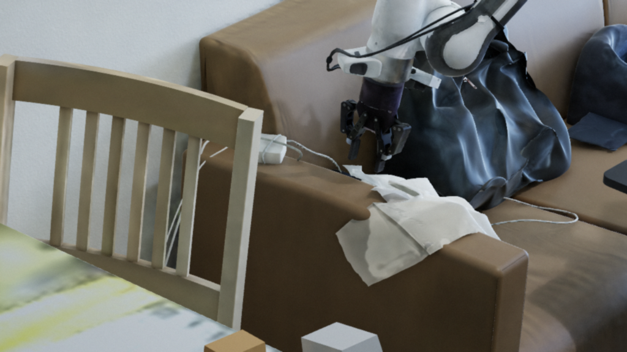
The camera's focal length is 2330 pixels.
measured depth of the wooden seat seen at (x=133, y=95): 12ft
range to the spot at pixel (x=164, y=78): 14ft
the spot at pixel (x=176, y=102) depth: 12ft
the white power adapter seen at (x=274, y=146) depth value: 14ft
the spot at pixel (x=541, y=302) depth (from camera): 14ft
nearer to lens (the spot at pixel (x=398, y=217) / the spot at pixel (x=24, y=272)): the spot at pixel (x=24, y=272)
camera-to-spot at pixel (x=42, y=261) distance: 11ft
